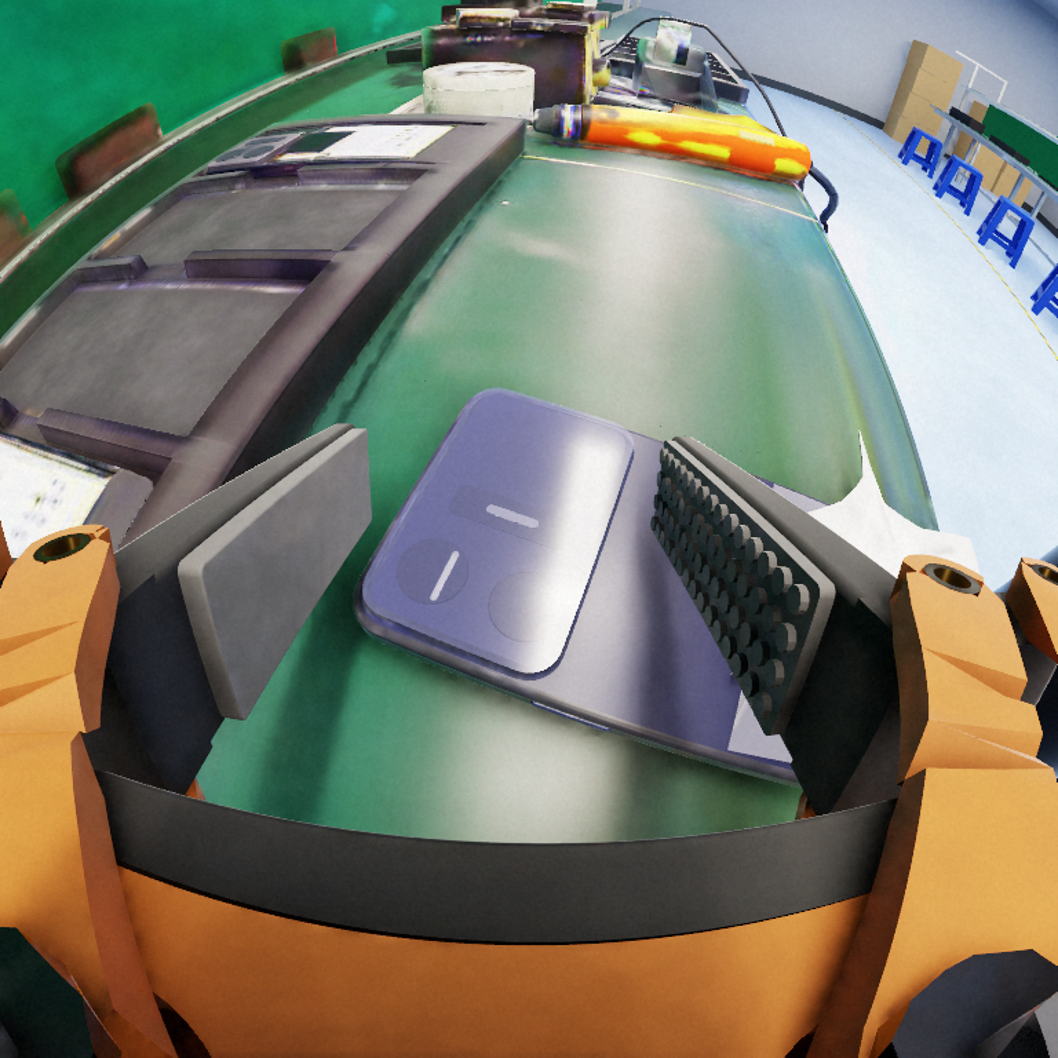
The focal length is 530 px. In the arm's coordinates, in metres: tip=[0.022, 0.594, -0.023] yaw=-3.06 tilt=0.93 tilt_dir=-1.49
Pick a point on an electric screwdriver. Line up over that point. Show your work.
Electric screwdriver: at (791, 160)
Where the gripper would land: (511, 506)
Offset right in the picture: about 0.187 m
Offset up in the picture: about 0.300 m
Picture right, in the arm's axes = (cos(yaw), sin(yaw)) = (cos(-3.06), sin(-3.06)) = (-0.997, -0.082)
Picture up, in the arm's axes = (-sin(yaw), cos(yaw)) = (0.082, -0.997)
Move = offset right * picture right + offset up * picture up = 0.187 * (-0.997, -0.082) + 0.300 * (0.082, -0.997) = (-0.162, -0.314) m
Target = tip + move = (0.022, 0.594) + (-0.162, -0.314) = (-0.140, 0.280) m
Distance to move = sqrt((-0.162)^2 + (-0.314)^2) = 0.353 m
Lined up before moving (within 0.02 m)? 0.353 >= 0.02, so no
